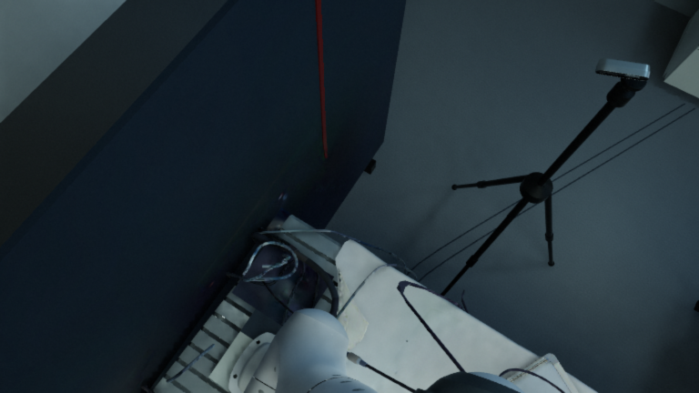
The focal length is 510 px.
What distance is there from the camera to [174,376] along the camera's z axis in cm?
103.8

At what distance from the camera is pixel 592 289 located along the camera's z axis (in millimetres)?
1926

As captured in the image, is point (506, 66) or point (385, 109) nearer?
point (385, 109)

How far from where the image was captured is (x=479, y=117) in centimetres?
219.9

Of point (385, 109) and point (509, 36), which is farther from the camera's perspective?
point (509, 36)

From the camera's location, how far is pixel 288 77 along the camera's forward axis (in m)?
0.944

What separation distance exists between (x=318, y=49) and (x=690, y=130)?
1.938 meters

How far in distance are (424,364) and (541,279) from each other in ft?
3.322

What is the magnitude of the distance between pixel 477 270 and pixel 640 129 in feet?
3.203

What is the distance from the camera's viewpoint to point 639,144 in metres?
2.162

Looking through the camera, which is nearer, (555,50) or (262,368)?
(262,368)

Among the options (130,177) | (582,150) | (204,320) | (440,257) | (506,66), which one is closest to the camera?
(130,177)

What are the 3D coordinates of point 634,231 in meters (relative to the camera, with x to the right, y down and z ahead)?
(1.128, 0.139, 2.015)

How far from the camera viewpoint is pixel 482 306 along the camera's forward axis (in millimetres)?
1897

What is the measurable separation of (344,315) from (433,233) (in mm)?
958

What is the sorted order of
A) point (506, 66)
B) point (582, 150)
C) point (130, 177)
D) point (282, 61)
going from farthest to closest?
point (506, 66) > point (582, 150) > point (282, 61) > point (130, 177)

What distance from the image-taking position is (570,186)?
2.085 metres

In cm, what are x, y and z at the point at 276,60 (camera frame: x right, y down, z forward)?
(-12.5, -23.1, 86.6)

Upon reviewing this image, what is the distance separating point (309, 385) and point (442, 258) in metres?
1.456

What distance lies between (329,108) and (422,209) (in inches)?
35.28

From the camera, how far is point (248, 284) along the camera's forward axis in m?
1.160

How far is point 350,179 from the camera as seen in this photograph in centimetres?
189.9

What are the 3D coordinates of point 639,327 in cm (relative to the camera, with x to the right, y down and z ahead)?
(106.6, 48.4, 187.5)
